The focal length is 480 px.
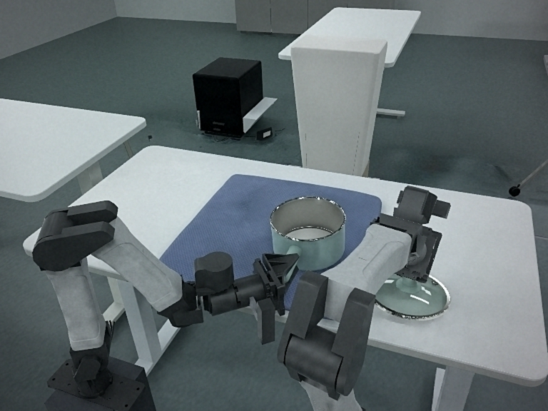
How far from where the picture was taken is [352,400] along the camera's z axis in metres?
0.69

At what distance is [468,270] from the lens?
1.07 metres

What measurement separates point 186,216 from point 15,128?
963mm

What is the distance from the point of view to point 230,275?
34.39 inches

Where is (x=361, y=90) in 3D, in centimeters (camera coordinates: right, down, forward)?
(39.6, -51.9, 217.2)

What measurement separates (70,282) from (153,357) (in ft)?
3.40

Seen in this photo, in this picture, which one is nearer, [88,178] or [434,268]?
[434,268]

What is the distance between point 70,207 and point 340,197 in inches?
28.66

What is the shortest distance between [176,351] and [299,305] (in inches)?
55.44

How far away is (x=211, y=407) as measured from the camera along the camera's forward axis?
5.379ft

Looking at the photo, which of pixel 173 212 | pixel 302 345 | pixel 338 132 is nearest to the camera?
pixel 302 345

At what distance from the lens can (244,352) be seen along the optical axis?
6.010 ft

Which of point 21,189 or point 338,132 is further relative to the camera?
point 338,132

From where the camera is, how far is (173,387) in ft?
5.62

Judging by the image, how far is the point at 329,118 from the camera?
7.550 ft

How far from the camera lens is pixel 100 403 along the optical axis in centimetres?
94.3

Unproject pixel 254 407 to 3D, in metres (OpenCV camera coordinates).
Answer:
(-0.067, 0.688, 1.636)
